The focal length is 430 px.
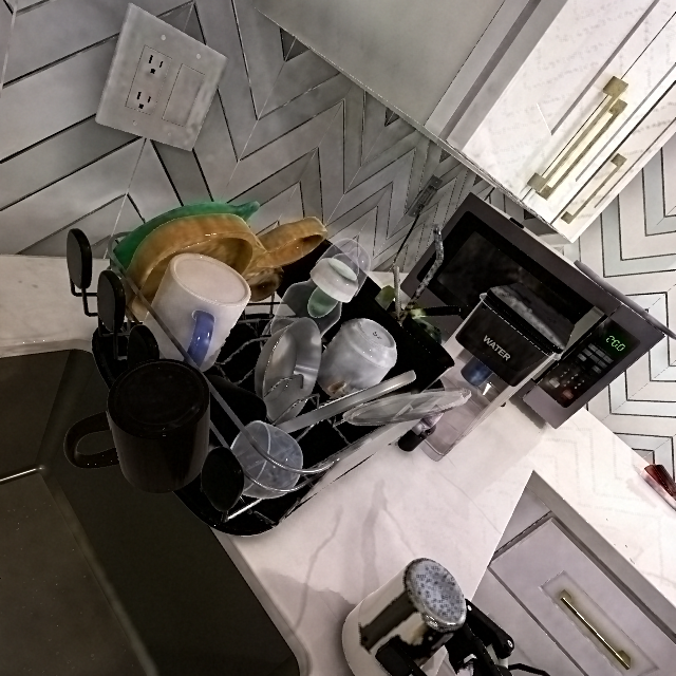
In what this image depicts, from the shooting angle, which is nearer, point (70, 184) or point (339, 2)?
point (339, 2)

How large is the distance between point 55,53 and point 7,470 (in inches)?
19.02

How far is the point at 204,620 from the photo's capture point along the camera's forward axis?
43.0 cm

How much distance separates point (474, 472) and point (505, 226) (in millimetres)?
604

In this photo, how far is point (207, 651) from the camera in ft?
1.41

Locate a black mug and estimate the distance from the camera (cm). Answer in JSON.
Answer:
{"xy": [173, 426], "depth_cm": 28.1}

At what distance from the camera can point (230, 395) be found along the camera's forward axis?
394 millimetres

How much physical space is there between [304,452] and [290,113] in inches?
19.63

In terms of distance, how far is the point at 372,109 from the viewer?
0.77 m

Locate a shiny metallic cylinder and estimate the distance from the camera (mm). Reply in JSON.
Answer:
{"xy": [416, 607], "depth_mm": 321}

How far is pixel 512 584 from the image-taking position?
2.994ft

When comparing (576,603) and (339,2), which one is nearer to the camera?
(339,2)

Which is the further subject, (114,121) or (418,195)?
(418,195)

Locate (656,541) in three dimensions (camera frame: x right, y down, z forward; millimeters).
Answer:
(675, 431, 910)

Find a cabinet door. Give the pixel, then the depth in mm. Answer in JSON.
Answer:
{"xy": [534, 109], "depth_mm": 437}

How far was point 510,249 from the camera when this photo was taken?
102.5cm

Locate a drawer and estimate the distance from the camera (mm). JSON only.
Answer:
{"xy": [644, 648], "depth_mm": 792}

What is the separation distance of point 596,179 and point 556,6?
25.19 inches

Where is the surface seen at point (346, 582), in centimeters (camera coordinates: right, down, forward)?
(0.9, 24.4, 42.8)

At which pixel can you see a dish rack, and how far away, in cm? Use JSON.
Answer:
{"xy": [221, 472], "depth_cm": 29.3}

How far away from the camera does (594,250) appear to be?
1.33 metres

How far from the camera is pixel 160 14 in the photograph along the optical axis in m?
0.45
